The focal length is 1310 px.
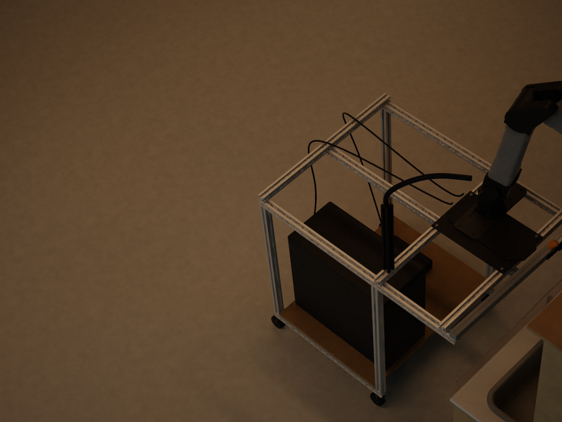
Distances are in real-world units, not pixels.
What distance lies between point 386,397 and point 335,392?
0.14m

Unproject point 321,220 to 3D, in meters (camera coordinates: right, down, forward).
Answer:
(0.103, 0.023, 3.361)

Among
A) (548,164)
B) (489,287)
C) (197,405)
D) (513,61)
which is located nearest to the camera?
(489,287)

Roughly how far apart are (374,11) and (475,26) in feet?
1.13

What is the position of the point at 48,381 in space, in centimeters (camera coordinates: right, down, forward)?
(-63.1, 46.3, 356.4)

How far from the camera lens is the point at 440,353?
3523 millimetres

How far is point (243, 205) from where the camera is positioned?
12.845 ft

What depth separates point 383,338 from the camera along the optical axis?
3195mm

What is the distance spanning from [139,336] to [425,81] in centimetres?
126.9

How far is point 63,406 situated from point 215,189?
0.84 m

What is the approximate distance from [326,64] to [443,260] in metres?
0.95

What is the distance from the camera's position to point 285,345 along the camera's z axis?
3.58 meters

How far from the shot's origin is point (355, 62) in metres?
4.28

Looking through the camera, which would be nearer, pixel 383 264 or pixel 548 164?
pixel 383 264

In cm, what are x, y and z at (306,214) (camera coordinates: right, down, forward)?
(7.5, 0.9, 387.5)

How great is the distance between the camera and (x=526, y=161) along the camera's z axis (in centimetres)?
394.1

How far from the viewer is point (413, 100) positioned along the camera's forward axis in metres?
4.14

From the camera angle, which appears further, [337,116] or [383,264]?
[337,116]

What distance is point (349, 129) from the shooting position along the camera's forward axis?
330.9 cm

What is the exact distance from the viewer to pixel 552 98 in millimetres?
2752

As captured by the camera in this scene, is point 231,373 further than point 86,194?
No

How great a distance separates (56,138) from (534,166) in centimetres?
149.0

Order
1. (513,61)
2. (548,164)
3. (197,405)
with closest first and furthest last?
1. (197,405)
2. (548,164)
3. (513,61)
